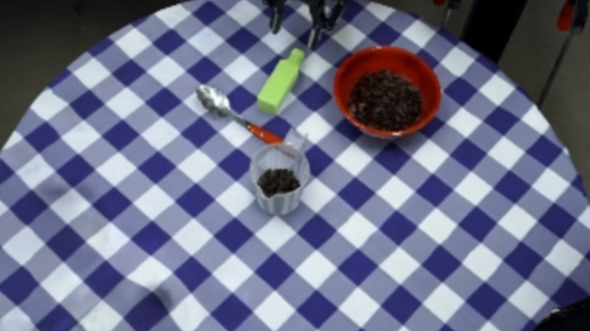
the clear plastic container at pixel (292, 159) width (real): 0.08 m
